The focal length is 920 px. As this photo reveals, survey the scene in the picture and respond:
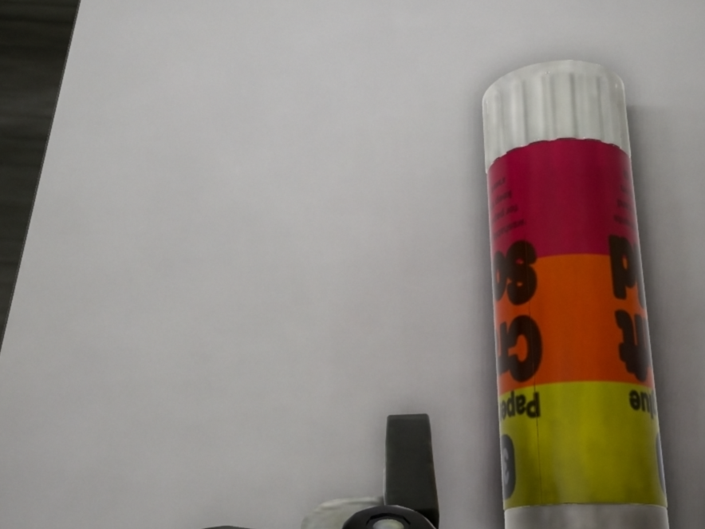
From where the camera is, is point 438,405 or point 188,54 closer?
point 438,405

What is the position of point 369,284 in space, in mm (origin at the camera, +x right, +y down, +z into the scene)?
(4, 4, 202)

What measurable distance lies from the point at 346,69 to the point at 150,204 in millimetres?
56

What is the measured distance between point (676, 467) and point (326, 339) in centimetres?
7.6

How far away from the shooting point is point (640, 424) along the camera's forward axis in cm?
16.3

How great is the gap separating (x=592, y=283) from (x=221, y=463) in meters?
0.083

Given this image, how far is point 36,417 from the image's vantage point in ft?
0.641

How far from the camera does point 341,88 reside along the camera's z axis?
0.715 feet

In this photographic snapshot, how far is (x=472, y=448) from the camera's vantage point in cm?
18.9

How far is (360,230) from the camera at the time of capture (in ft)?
0.676

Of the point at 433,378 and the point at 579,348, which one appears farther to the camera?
the point at 433,378

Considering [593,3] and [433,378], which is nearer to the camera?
[433,378]

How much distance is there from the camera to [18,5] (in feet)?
4.127

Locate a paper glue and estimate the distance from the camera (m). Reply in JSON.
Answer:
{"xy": [560, 268], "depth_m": 0.170}

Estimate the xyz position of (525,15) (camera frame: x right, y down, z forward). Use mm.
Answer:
(41, -60, 222)

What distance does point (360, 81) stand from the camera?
0.218 meters

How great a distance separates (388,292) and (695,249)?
67 millimetres

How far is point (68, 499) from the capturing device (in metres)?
0.190
